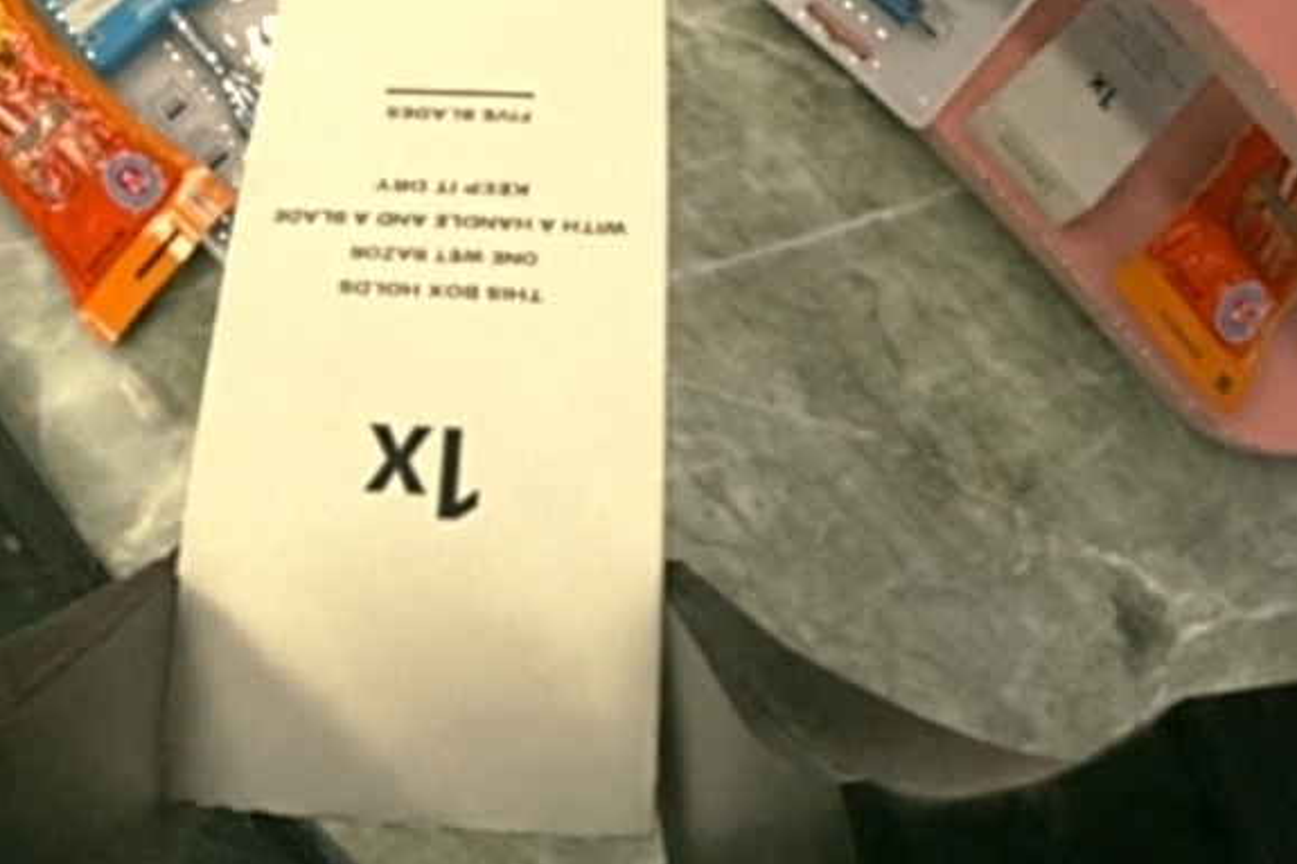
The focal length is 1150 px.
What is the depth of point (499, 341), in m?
0.14
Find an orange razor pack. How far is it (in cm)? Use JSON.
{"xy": [1185, 269], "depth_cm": 41.3}
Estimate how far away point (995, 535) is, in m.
0.44
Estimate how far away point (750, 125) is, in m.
0.46
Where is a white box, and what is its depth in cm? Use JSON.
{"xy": [382, 501], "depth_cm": 12.9}
